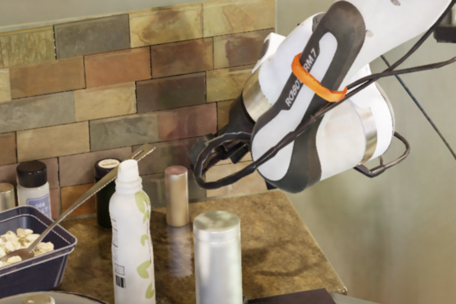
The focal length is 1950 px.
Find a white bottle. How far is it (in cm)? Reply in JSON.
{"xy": [137, 283], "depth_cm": 243.9}
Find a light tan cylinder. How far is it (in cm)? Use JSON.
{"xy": [176, 192], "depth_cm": 264.8}
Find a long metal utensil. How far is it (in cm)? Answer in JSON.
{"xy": [98, 185], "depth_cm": 258.7}
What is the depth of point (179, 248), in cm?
261.9
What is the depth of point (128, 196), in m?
2.39
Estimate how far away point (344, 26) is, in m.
2.13
